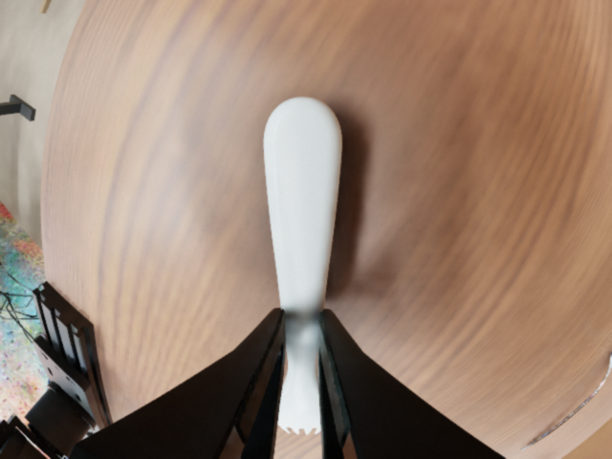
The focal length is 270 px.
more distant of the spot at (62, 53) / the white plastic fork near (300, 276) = spot at (62, 53)
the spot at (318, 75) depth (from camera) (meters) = 0.078
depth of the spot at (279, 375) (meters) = 0.077
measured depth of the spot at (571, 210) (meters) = 0.079
